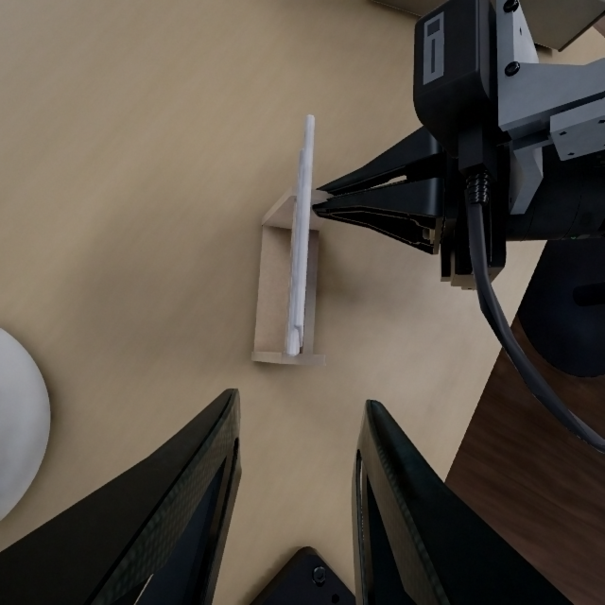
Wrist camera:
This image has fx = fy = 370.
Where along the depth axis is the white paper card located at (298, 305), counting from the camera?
12.5 cm
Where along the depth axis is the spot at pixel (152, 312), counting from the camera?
24.6 cm
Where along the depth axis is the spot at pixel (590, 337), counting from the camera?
130.4 cm
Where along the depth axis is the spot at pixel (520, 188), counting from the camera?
15.4 cm
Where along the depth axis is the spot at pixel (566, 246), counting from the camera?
133.0 cm
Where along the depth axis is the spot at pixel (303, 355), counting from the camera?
20.7 cm
